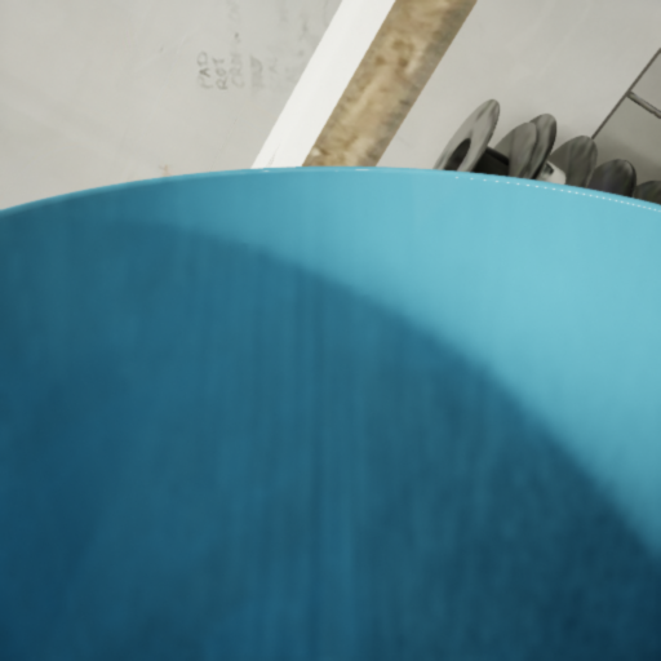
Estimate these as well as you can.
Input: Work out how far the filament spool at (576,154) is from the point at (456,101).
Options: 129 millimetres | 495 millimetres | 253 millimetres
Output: 253 millimetres
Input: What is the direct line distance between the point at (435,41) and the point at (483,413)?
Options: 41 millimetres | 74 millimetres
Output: 74 millimetres
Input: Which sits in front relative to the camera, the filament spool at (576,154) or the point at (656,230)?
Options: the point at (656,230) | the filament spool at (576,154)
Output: the point at (656,230)
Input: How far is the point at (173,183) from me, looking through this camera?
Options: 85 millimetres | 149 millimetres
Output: 85 millimetres
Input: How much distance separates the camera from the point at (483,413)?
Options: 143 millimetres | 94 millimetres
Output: 94 millimetres
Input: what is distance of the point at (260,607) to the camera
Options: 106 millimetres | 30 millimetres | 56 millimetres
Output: 106 millimetres
